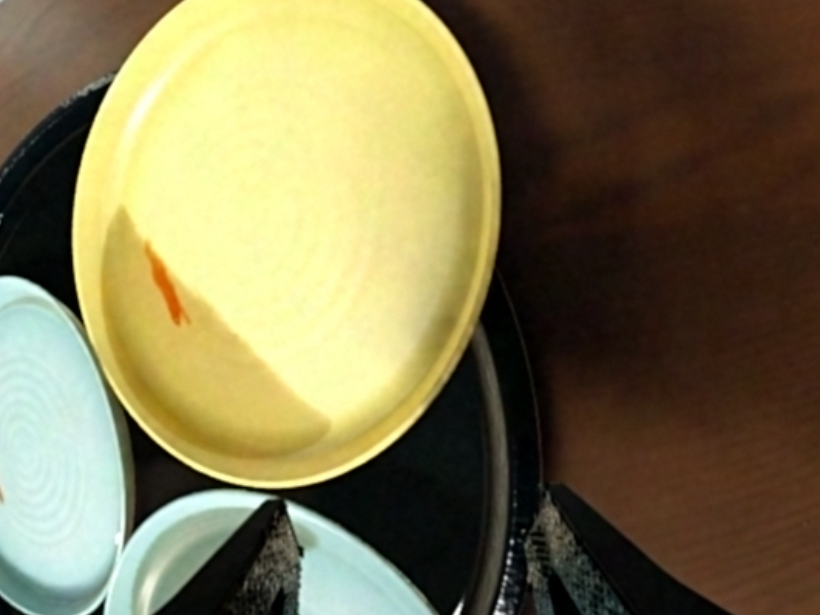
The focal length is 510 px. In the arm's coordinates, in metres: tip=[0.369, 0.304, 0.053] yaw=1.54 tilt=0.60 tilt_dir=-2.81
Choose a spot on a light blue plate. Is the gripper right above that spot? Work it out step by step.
Light blue plate: pixel (5, 479)
Spot straight below the gripper: (462, 455)
Error right in the picture: about -0.254 m
Error up in the picture: about -0.021 m
Picture right, in the arm's axes = (cos(yaw), sin(yaw)) = (cos(1.54), sin(1.54)) = (0.031, 1.000)
Picture up, in the arm's axes = (-sin(yaw), cos(yaw)) = (-1.000, 0.031)
Move = error right * picture right + error up * picture up = -0.254 * (0.031, 1.000) + (-0.021) * (-1.000, 0.031) = (0.013, -0.255) m
Target = tip + move = (0.369, 0.304) + (0.013, -0.255) = (0.382, 0.049) m
Length of the move = sqrt(0.013^2 + (-0.255)^2) = 0.255 m
Lined up (within 0.02 m)? 0.255 >= 0.02, so no
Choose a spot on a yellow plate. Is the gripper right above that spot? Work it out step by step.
Yellow plate: pixel (280, 192)
Spot straight below the gripper: (462, 455)
Error right in the picture: about -0.053 m
Error up in the picture: about 0.089 m
Picture right, in the arm's axes = (cos(yaw), sin(yaw)) = (cos(1.54), sin(1.54)) = (0.031, 1.000)
Picture up, in the arm's axes = (-sin(yaw), cos(yaw)) = (-1.000, 0.031)
Move = error right * picture right + error up * picture up = -0.053 * (0.031, 1.000) + 0.089 * (-1.000, 0.031) = (-0.091, -0.050) m
Target = tip + move = (0.369, 0.304) + (-0.091, -0.050) = (0.278, 0.254) m
Length of the move = sqrt((-0.091)^2 + (-0.050)^2) = 0.104 m
Lined up (within 0.02 m)? 0.104 >= 0.02, so no
